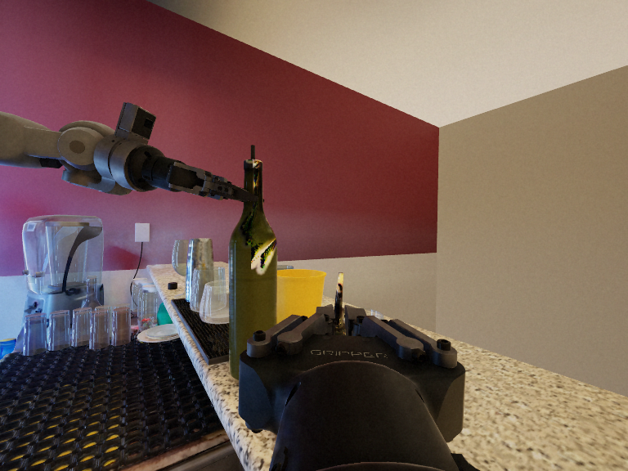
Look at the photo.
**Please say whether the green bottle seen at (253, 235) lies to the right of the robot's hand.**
no

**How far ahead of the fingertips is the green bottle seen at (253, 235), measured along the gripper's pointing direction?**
0.131 m

